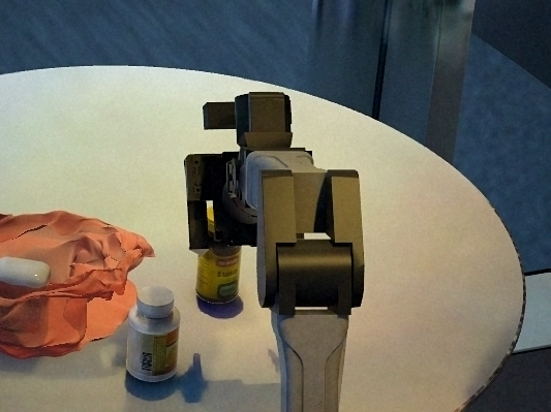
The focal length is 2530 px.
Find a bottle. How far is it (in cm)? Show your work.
Location: (155, 357)
Edge pixels: (127, 341), (178, 344)
Apparent span = √((178 − 127)² + (344 − 341)²) = 51 px
True span ≈ 5.6 cm
Depth = focal length × true span ÷ apparent span = 2530 × 5.6 ÷ 51 = 277.8 cm
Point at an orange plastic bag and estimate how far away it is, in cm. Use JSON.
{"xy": [67, 316], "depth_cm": 275.3}
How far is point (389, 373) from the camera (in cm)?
278.2
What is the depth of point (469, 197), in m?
3.11
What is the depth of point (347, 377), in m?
2.77
